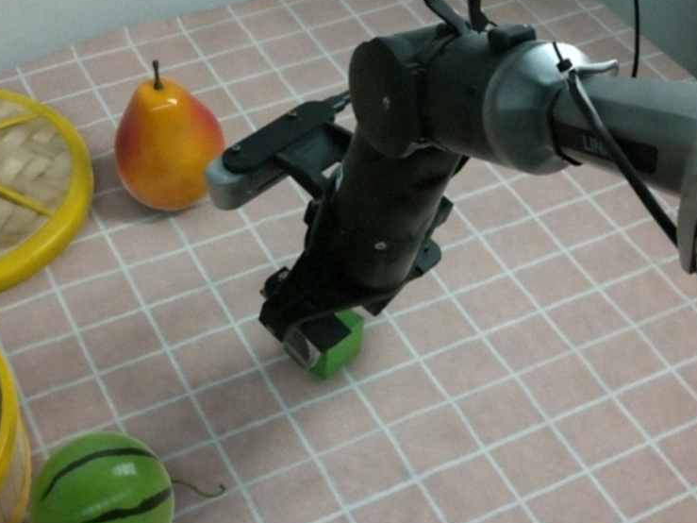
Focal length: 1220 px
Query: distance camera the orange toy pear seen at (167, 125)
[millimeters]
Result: roughly 826 mm
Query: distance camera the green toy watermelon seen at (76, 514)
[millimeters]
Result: roughly 623 mm
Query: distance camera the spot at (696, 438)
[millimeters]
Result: roughly 755 mm
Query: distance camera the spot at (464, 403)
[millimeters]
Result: roughly 763 mm
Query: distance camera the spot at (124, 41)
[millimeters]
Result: roughly 1005 mm
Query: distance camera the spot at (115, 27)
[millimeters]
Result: roughly 1015 mm
